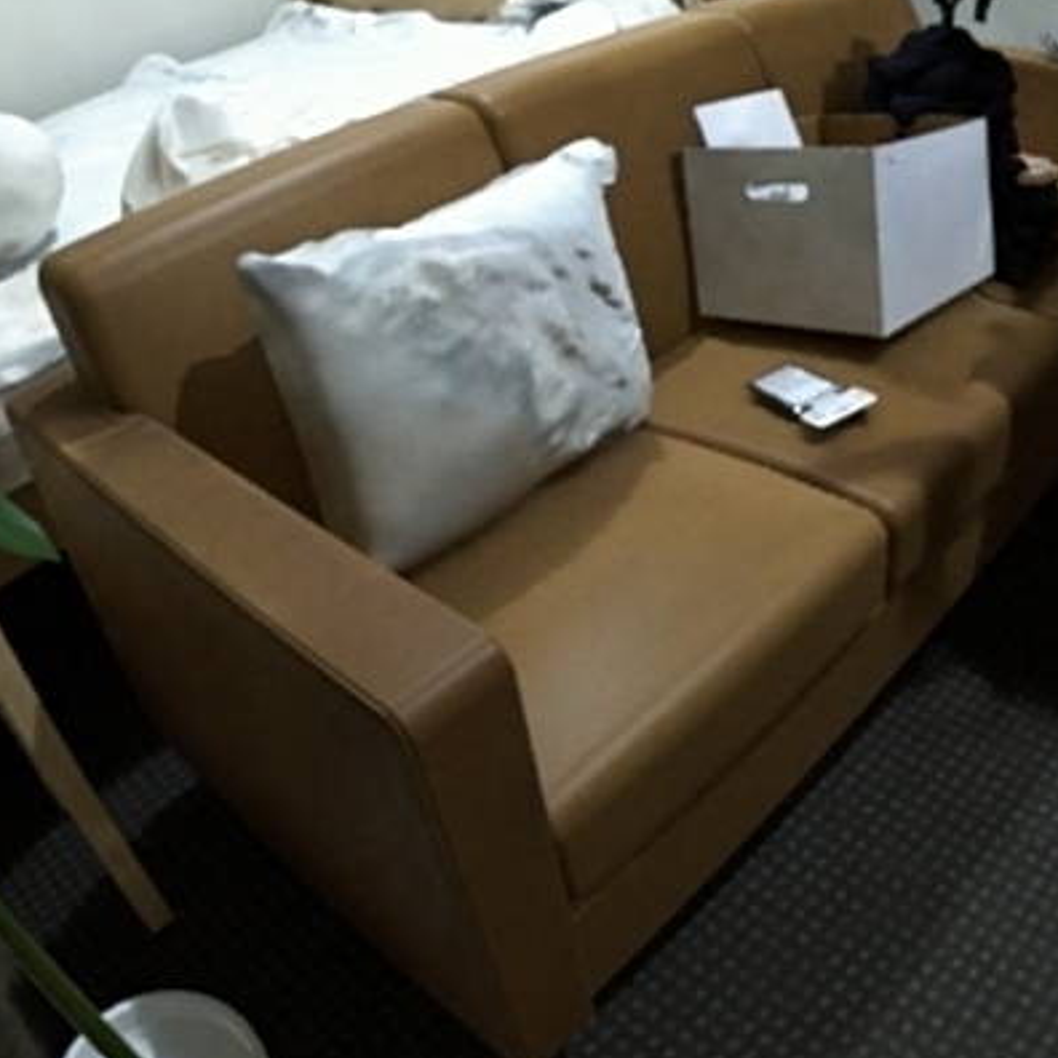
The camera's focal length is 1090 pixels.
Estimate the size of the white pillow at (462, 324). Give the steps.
Actual size ≈ 33.5 cm
Edges: (426, 216), (520, 496)
Size in pixels = sqrt((520 - 426)^2 + (496 - 216)^2) = 295 px
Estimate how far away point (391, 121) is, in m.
1.330
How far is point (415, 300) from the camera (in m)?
1.081
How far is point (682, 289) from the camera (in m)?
1.622
